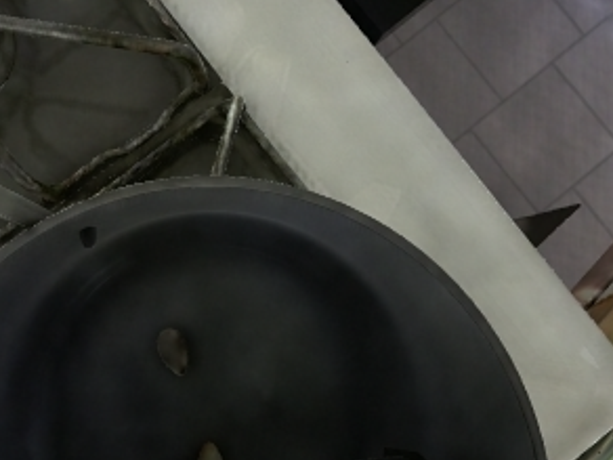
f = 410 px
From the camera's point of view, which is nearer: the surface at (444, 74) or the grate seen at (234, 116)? The grate seen at (234, 116) is the nearer one.
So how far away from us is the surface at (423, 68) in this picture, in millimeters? Close to 1274 mm.
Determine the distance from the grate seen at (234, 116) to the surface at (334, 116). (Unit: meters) About 0.068 m apart.
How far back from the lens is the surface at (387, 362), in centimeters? The depth is 18.6 cm.
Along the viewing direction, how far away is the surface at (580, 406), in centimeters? 25.2 cm or so.
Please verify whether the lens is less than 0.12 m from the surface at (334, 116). No.
